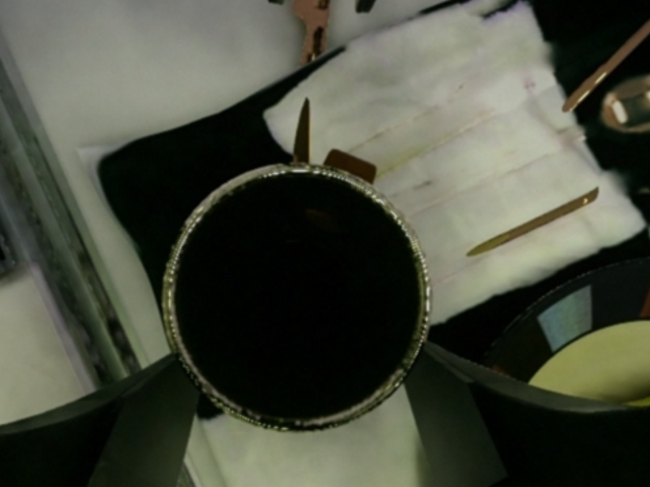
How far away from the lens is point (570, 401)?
0.223 ft

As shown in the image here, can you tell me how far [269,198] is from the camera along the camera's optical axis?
0.11 meters

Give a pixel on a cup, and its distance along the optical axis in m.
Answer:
(215, 250), 0.117 m

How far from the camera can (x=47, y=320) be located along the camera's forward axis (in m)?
0.17

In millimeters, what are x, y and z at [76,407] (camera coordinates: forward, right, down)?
(72, -61, 40)

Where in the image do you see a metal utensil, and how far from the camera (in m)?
(540, 221), 0.187 m

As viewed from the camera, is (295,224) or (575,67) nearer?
(295,224)

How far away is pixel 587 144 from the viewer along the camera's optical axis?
195 millimetres

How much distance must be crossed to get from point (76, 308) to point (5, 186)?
81 mm

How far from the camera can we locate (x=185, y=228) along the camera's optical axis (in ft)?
0.31

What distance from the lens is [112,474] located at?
7.1 cm

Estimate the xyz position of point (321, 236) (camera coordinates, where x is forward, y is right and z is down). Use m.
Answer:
(0.171, -0.003, -0.003)

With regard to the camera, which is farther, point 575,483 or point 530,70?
point 530,70

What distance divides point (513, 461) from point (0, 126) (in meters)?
0.30

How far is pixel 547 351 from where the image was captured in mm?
170

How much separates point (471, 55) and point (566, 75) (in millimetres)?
53

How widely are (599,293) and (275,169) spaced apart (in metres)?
0.17

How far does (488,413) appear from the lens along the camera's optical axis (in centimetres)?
8.0

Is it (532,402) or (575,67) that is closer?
(532,402)
